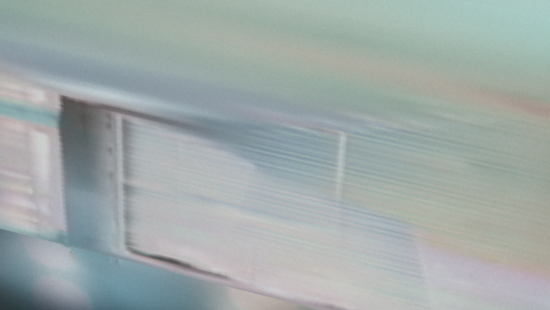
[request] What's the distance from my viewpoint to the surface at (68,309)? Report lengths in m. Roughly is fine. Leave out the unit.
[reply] 4.4
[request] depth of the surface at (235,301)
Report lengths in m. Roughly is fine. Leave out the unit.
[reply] 4.1
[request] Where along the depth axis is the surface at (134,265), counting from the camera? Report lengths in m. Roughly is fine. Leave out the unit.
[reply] 4.2
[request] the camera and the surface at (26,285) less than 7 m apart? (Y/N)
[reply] Y
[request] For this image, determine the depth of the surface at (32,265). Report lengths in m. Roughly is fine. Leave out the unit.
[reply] 4.3
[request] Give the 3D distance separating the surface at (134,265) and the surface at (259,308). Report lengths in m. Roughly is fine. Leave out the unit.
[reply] 0.4
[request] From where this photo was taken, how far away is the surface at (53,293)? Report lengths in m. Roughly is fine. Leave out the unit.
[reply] 4.4
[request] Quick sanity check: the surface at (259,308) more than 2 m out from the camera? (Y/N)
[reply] Y
